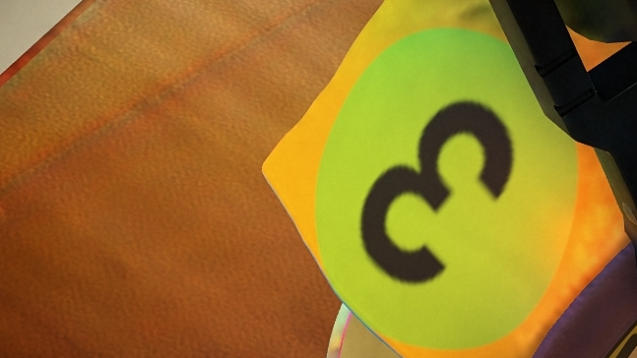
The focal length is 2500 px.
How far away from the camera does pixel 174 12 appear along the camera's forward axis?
0.735 meters

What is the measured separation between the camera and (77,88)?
2.369 ft

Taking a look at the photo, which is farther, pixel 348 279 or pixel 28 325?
pixel 28 325

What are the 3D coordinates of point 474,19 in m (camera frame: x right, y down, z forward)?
(0.029, -0.030, 0.472)

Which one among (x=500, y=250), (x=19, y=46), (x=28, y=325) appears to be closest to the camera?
(x=500, y=250)

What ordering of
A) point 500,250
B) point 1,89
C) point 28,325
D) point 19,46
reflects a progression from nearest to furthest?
point 500,250, point 28,325, point 1,89, point 19,46

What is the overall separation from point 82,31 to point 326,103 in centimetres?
25.7

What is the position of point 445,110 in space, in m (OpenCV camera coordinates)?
(0.024, -0.013, 0.473)

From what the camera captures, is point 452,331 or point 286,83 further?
point 286,83

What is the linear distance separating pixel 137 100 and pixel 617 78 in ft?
1.049

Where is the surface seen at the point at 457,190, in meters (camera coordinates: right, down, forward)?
(0.026, 0.002, 0.469)

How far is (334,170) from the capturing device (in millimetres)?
487

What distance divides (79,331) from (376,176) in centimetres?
21.0

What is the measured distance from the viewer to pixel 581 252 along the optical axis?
1.489 feet

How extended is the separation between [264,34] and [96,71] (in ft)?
0.163

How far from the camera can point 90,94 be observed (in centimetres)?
72.0

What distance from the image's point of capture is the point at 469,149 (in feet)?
1.538

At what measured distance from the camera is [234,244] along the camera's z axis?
0.683m

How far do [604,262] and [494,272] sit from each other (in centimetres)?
2.2

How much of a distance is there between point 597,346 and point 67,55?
0.971ft

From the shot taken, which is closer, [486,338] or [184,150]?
[486,338]

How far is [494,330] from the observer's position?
46.3 centimetres

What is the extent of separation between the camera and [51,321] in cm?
67.4
